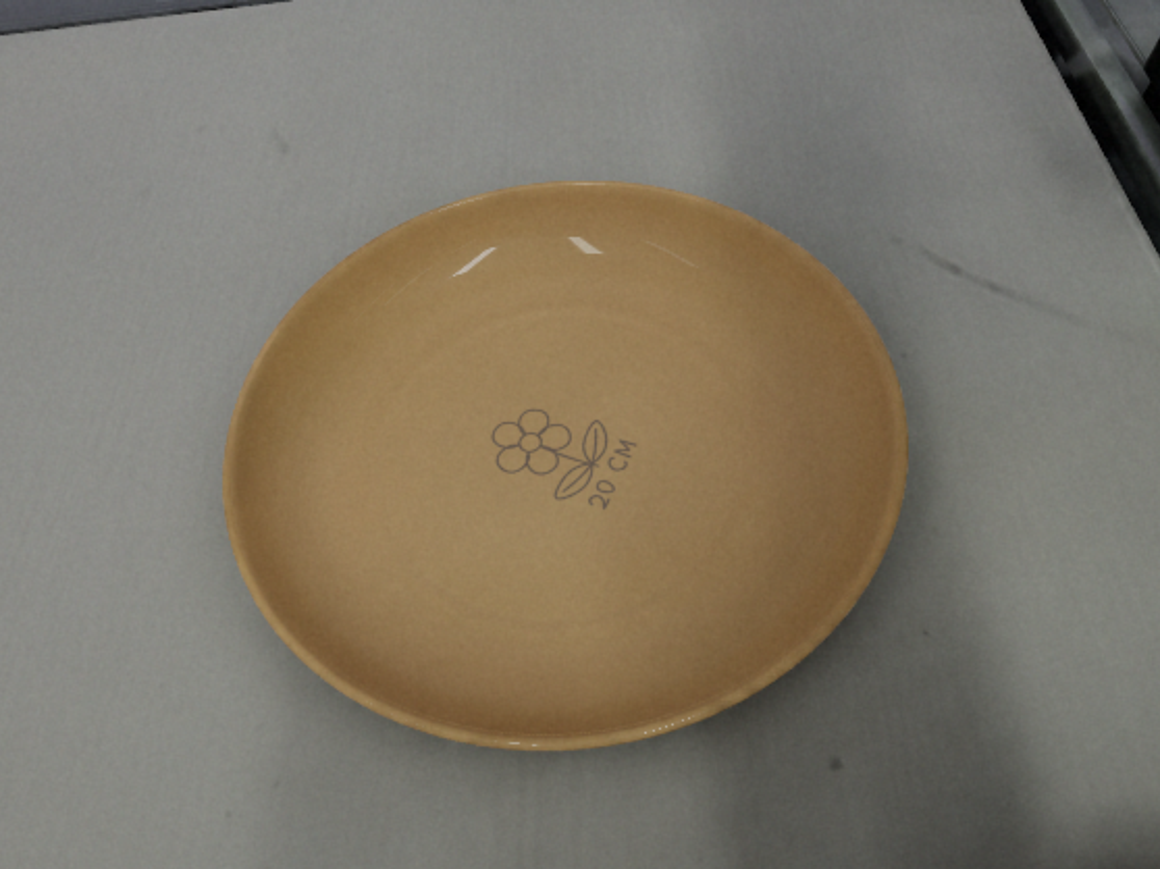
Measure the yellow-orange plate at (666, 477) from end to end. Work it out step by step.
Real size ≈ 19.9 cm
Edges: (222, 465), (907, 465)
Size in the image = 907 − 222 = 685 px
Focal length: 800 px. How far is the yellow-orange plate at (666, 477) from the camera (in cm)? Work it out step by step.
Distance = focal length × real size / size in the image = 800 × 19.9 / 685 = 23.2 cm
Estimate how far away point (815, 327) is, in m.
0.256
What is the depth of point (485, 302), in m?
0.294
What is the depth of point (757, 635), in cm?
21.4
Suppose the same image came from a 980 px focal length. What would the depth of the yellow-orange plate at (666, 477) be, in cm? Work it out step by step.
Distance = focal length × real size / size in the image = 980 × 19.9 / 685 = 28.5 cm
